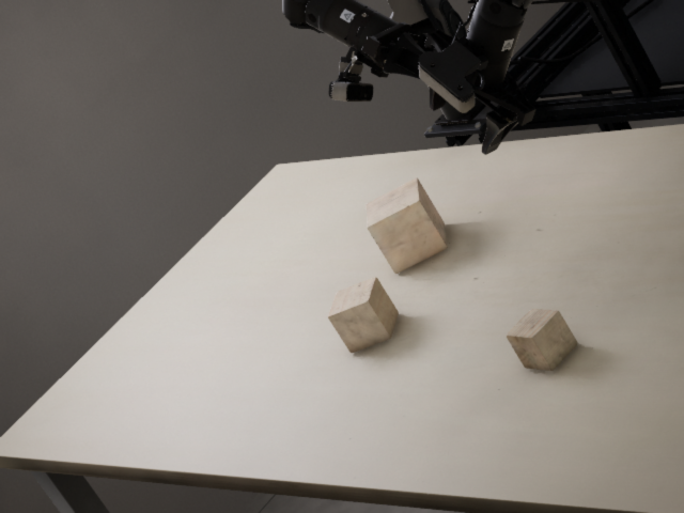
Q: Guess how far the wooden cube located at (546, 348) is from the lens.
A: 2.37 metres
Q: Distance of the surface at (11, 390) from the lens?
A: 3.82 metres
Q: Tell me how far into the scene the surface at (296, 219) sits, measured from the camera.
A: 3.16 metres
